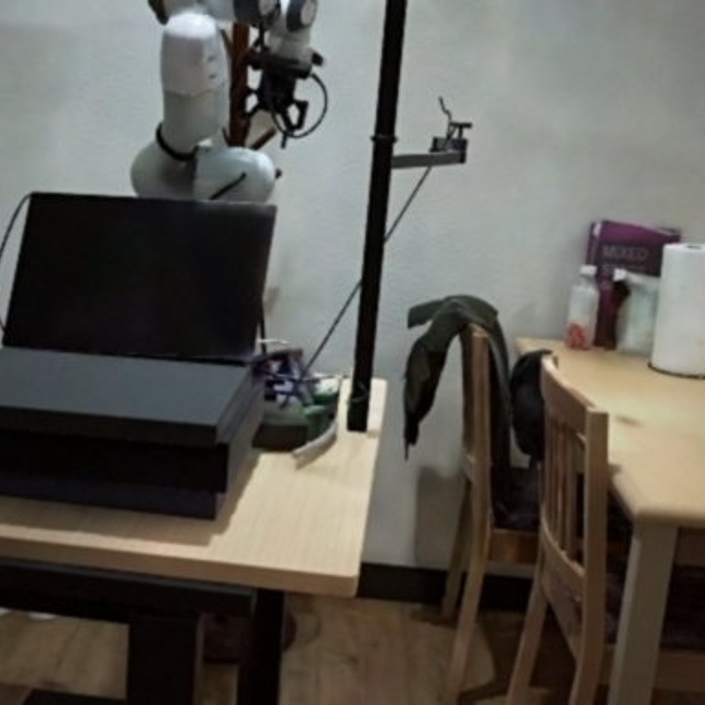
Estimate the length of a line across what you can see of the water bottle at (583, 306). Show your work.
Real size ≈ 21.0 cm
Edge pixels: (578, 350), (588, 266)
Size in pixels = √((588 - 578)² + (350 - 266)²) = 85 px
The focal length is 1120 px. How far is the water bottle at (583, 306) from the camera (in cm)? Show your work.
Distance = focal length × real size / size in pixels = 1120 × 21.0 / 85 = 276.7 cm
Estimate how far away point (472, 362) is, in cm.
251.9
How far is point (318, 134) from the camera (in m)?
2.871
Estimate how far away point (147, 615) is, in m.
1.242
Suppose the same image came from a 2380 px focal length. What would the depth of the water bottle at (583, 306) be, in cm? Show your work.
Distance = focal length × real size / size in pixels = 2380 × 21.0 / 85 = 588.0 cm
